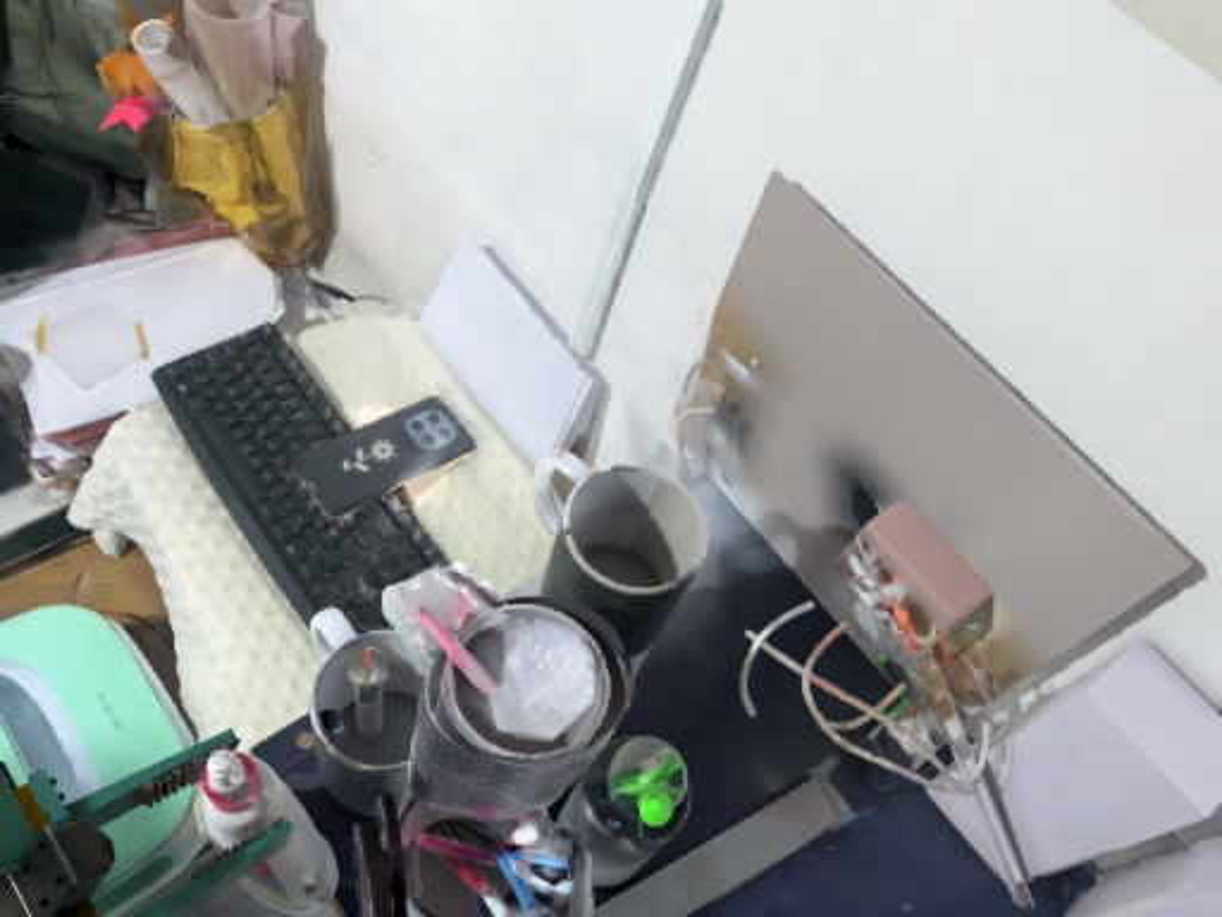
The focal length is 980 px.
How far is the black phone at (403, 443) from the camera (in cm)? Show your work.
Real span ≈ 16.9 cm
Opposite edges: (308, 491), (457, 417)
Span in the image = √((457 − 308)² + (491 − 417)²) = 166 px
Distance from the camera = focal length × real span / span in the image = 980 × 16.9 / 166 = 99.8 cm
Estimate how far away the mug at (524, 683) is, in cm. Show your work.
Real span ≈ 10.3 cm
Opposite edges: (420, 699), (632, 668)
Span in the image = √((632 − 420)² + (699 − 668)²) = 214 px
Distance from the camera = focal length × real span / span in the image = 980 × 10.3 / 214 = 47.2 cm
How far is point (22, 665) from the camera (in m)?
0.856
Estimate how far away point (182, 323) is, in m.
1.075
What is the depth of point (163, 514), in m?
0.913
